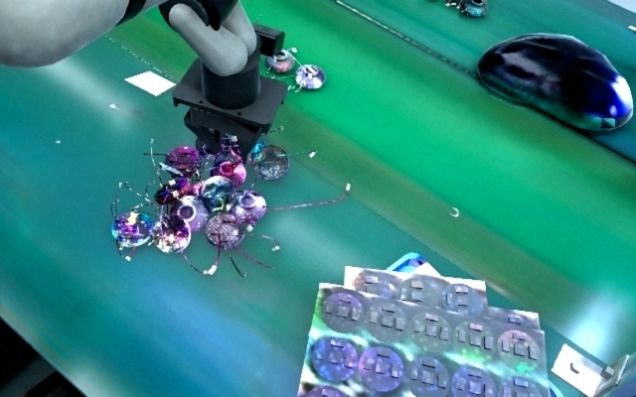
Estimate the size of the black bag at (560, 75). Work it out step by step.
True size ≈ 21.5 cm
Edges: (491, 46), (632, 106)
Apparent size = √((632 − 491)² + (106 − 46)²) = 153 px
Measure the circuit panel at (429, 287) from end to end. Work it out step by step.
True size ≈ 14.6 cm
Edges: (344, 269), (486, 300)
Apparent size = √((486 − 344)² + (300 − 269)²) = 145 px
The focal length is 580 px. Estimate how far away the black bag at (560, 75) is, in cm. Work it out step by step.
Depth = focal length × true size ÷ apparent size = 580 × 21.5 ÷ 153 = 81.5 cm
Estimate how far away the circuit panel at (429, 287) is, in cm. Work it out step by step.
Depth = focal length × true size ÷ apparent size = 580 × 14.6 ÷ 145 = 58.4 cm
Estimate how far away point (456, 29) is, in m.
0.922
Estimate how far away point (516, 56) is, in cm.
83.1
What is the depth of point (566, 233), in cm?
69.8
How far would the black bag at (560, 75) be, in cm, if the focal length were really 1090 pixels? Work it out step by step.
Depth = focal length × true size ÷ apparent size = 1090 × 21.5 ÷ 153 = 153.2 cm
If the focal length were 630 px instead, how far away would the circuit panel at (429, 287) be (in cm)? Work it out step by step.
Depth = focal length × true size ÷ apparent size = 630 × 14.6 ÷ 145 = 63.4 cm
